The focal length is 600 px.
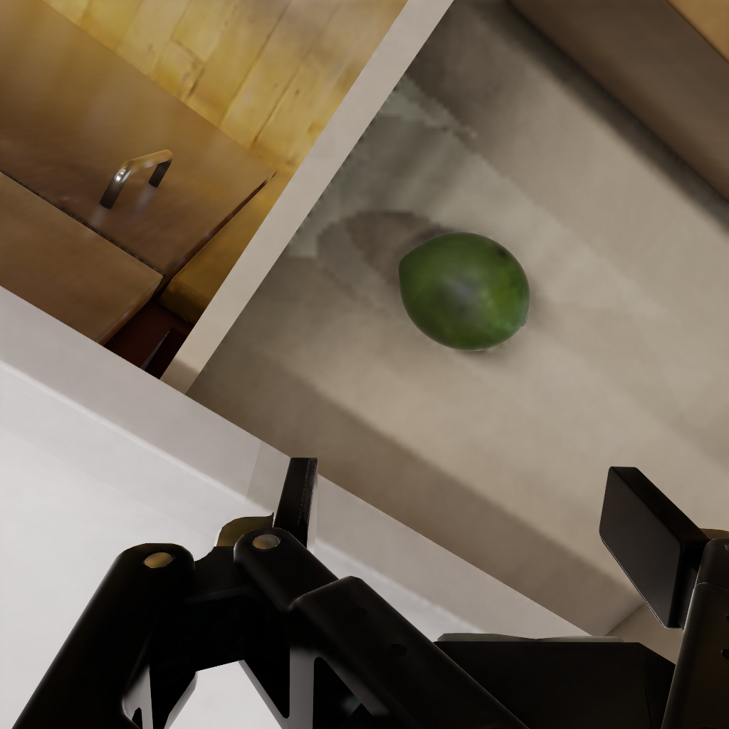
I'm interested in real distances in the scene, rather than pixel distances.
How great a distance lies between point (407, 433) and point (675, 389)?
0.16 meters

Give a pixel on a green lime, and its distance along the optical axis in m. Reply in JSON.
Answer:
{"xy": [481, 296], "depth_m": 0.278}

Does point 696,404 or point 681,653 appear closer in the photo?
point 681,653

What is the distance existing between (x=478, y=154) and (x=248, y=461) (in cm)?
19.7

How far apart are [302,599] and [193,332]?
0.558ft

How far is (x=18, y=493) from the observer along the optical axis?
190mm

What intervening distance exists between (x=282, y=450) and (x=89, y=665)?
11.62 inches

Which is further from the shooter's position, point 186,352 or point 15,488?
point 186,352

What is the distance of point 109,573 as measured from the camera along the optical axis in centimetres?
10.2

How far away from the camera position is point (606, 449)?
38.0cm

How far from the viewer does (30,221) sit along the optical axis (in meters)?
0.32

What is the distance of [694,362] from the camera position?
356 mm

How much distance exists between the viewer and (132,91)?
70.1cm

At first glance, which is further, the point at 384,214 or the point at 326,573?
the point at 384,214

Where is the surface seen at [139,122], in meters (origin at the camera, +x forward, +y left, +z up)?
(0.612, 0.228, 0.245)

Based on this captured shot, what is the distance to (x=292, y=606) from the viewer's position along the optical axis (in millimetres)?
94

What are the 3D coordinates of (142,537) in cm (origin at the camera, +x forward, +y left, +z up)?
(19.8, 7.3, -5.7)

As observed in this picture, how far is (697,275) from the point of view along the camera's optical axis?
0.34 metres
